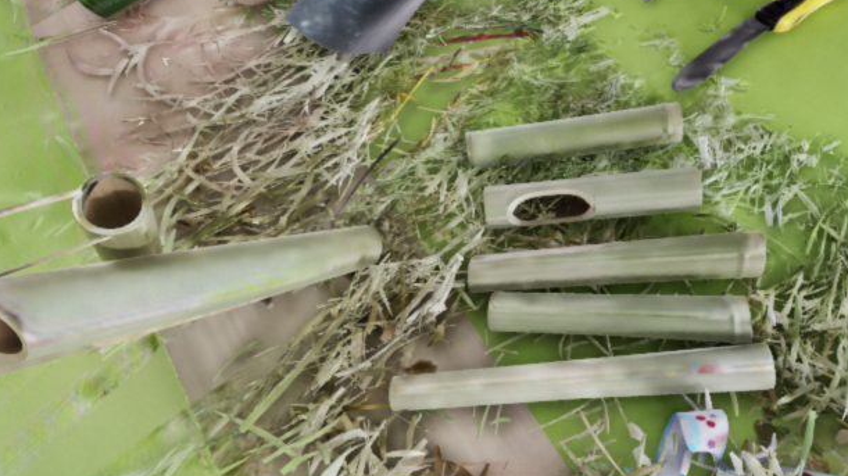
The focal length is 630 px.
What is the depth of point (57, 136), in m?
0.64
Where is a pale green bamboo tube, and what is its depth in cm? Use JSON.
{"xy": [653, 183], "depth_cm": 48.8}
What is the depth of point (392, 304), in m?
0.50
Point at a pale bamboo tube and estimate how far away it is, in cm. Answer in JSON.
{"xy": [734, 361], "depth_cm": 42.6}
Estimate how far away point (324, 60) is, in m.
0.61
